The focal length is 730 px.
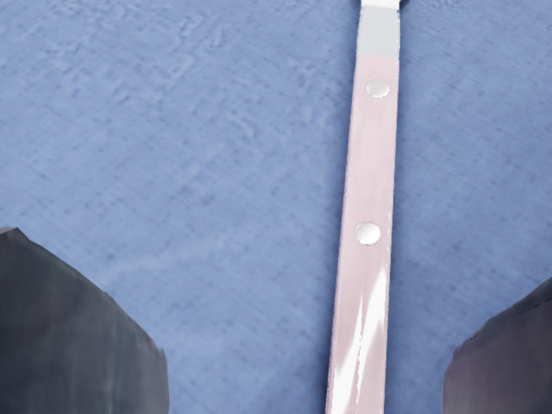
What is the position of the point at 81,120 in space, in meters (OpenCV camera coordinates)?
(-0.053, -0.023, 0.200)

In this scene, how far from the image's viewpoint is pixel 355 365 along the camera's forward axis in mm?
151

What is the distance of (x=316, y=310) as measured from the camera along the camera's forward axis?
16.8cm

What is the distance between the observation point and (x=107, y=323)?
0.073 metres

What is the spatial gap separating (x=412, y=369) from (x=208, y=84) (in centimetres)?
9.9

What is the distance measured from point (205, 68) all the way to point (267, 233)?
0.060 metres

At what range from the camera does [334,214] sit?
184mm

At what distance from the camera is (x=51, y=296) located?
0.058 m

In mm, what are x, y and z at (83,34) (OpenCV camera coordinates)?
(-57, -51, 219)

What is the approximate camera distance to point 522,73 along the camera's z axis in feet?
0.709

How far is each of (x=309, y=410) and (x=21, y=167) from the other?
9.6 centimetres

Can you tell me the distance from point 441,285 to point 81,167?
0.313 feet

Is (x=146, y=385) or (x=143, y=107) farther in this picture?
(x=143, y=107)

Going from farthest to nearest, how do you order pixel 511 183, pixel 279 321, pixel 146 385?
1. pixel 511 183
2. pixel 279 321
3. pixel 146 385

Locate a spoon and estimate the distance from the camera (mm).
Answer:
[374,163], 180 mm

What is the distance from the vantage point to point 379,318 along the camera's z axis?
15.7 cm

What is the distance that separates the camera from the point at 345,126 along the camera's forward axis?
0.201 meters

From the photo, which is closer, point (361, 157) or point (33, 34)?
point (361, 157)
